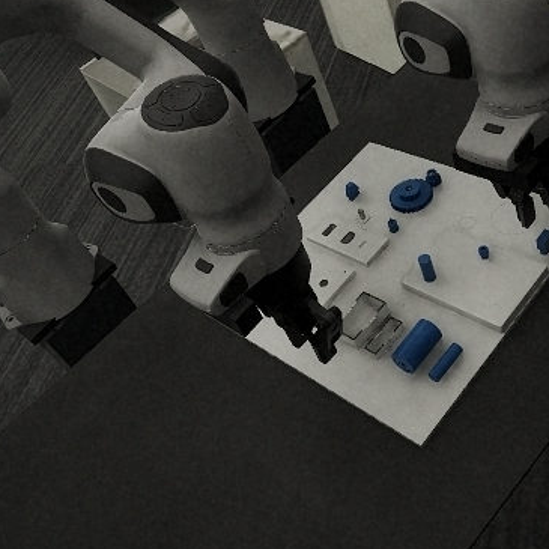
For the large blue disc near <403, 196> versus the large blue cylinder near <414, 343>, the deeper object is the large blue disc.
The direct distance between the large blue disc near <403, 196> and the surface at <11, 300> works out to 60.1 cm.
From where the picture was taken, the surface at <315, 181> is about 118.4 cm away.
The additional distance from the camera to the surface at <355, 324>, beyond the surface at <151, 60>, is 25.1 cm.
